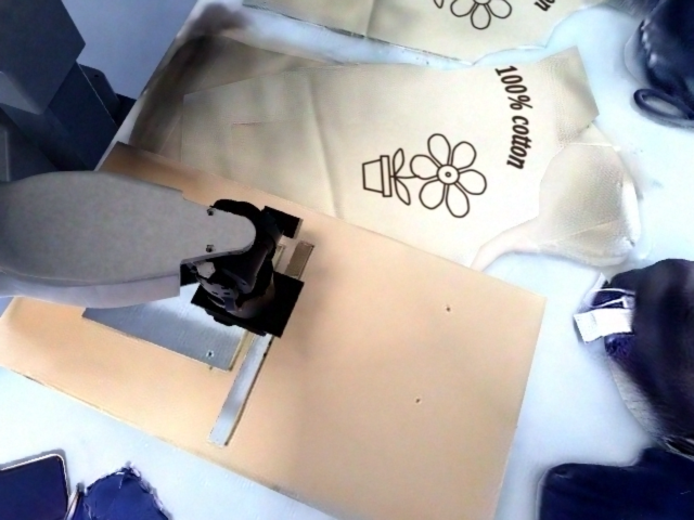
How far off is the spot at pixel x=319, y=339 from whoever took this picture, in mm? 670 millimeters
Give me the range from the camera to the white label tag at pixel x=600, y=312. I need it in mm. 746 millimeters
How far away does the spot at pixel x=202, y=67 sit from the point where this was shot, in mm? 864 millimeters
What's the camera's distance to the spot at pixel x=689, y=430, in mm? 689 millimeters
Estimate depth: the spot at pixel x=495, y=79. I need it in mm. 877 millimeters
What's the depth of the spot at pixel x=690, y=54 in this frame, in mm? 847 millimeters
Find the distance between the spot at pixel x=579, y=167 and the camera. I need it in mm. 824 millimeters
distance the spot at pixel x=579, y=167 and the spot at pixel x=689, y=430
I need it in mm. 385 millimeters
